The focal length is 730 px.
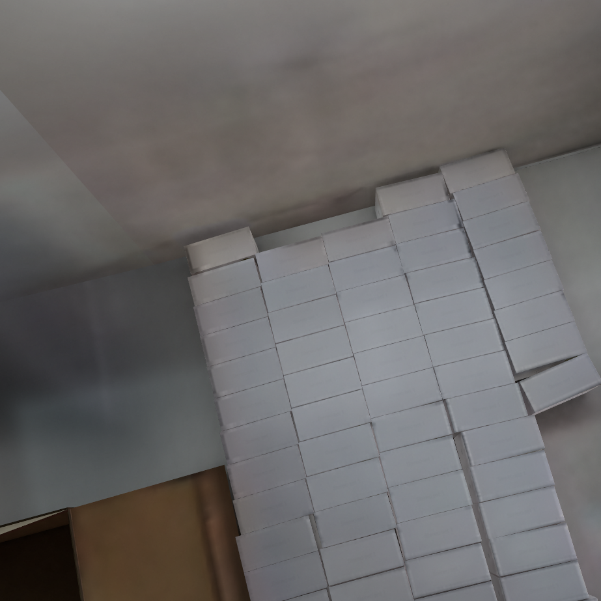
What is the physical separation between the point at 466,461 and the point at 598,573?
0.239 m

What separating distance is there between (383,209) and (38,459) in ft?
2.117

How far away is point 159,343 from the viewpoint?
1152 millimetres

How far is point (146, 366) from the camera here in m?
1.144

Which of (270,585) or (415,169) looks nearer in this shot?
(270,585)

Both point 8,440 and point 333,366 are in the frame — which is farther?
point 8,440

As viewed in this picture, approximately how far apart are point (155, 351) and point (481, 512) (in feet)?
1.773

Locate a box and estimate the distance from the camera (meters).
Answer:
(443, 212), 1.075 meters

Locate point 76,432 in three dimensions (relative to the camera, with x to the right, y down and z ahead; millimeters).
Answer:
(-343, 203, 1125)

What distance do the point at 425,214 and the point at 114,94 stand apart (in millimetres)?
507

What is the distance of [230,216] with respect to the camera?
1.087 metres

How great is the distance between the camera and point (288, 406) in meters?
1.017

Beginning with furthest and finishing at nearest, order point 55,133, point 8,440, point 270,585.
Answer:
point 8,440
point 270,585
point 55,133

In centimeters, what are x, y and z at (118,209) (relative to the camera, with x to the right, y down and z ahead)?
(-24.3, -12.2, 97.9)

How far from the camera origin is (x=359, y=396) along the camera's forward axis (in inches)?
39.84

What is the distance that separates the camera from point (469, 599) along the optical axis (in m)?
0.929

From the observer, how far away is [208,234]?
1.127 metres

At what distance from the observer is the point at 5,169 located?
82.7cm
